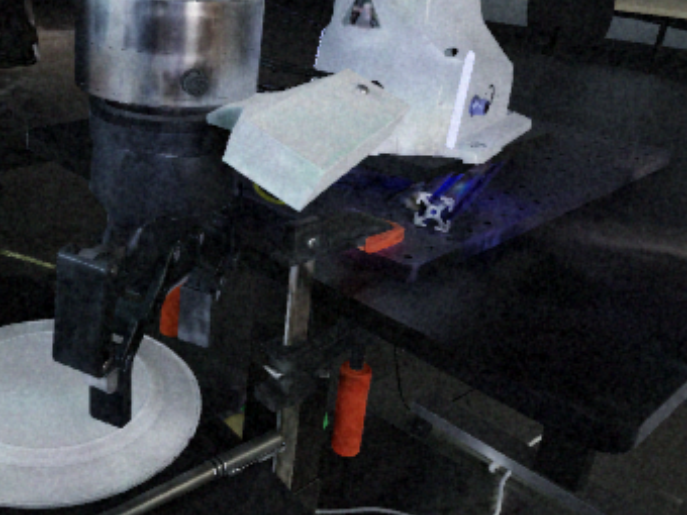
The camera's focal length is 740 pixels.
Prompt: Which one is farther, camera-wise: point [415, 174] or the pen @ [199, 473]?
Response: point [415, 174]

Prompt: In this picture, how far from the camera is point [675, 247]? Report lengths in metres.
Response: approx. 0.62 m

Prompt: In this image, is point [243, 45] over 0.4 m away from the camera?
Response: no

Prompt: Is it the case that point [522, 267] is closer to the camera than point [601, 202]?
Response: yes

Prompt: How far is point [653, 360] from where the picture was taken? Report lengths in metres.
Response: approx. 0.46 m

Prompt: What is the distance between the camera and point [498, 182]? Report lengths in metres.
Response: approx. 0.68 m

